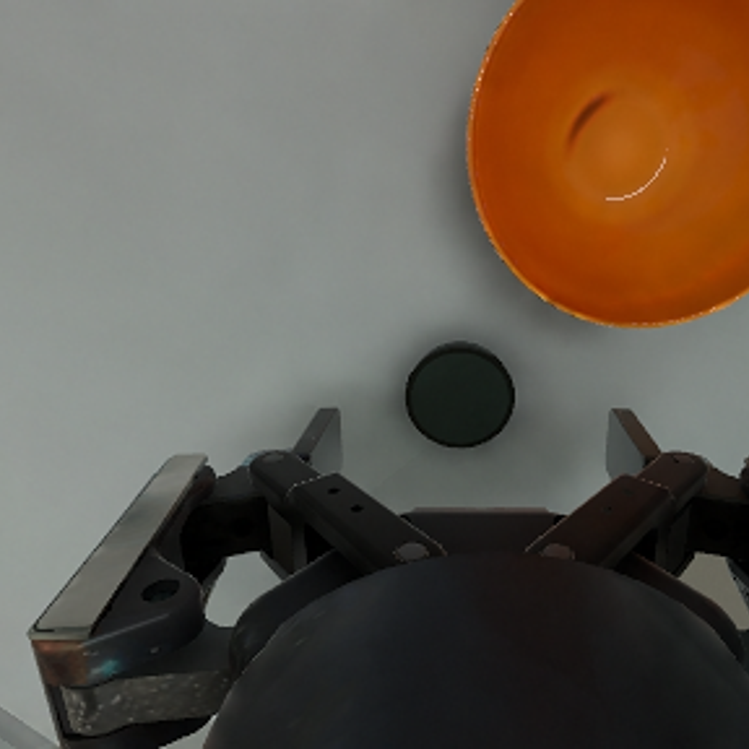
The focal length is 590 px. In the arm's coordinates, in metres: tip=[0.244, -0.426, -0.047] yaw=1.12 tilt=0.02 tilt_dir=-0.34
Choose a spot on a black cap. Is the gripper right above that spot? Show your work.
Black cap: pixel (469, 394)
Going straight down, the gripper lands at: (471, 375)
Error right in the image ≈ -0.001 m
Error up in the image ≈ -0.008 m
Image right, in the arm's axes = (cos(yaw), sin(yaw)) = (cos(1.12), sin(1.12)) = (0.436, 0.900)
Image up, in the arm's axes = (-sin(yaw), cos(yaw)) = (-0.900, 0.436)
Move = error right · image right + error up · image up = -0.001 · (0.436, 0.900) + (-0.008) · (-0.900, 0.436) = (0.007, -0.004) m
New position = tip + move = (0.244, -0.426) + (0.007, -0.004) = (0.251, -0.430) m
Length of the move = √(0.007² + (-0.004)²) = 0.008 m
Lined up (within 0.02 m)? 0.008 < 0.02, so yes
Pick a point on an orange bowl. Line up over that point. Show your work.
Orange bowl: pixel (719, 102)
Going straight down, the gripper lands at: (471, 375)
Error right in the image ≈ 0.087 m
Error up in the image ≈ 0.103 m
Image right, in the arm's axes = (cos(yaw), sin(yaw)) = (cos(1.12), sin(1.12)) = (0.436, 0.900)
Image up, in the arm's axes = (-sin(yaw), cos(yaw)) = (-0.900, 0.436)
Move = error right · image right + error up · image up = 0.087 · (0.436, 0.900) + 0.103 · (-0.900, 0.436) = (-0.055, 0.123) m
New position = tip + move = (0.244, -0.426) + (-0.055, 0.123) = (0.189, -0.303) m
Length of the move = √((-0.055)² + 0.123²) = 0.135 m
Lined up to begin with (within 0.02 m)? 0.135 ≥ 0.02, so no
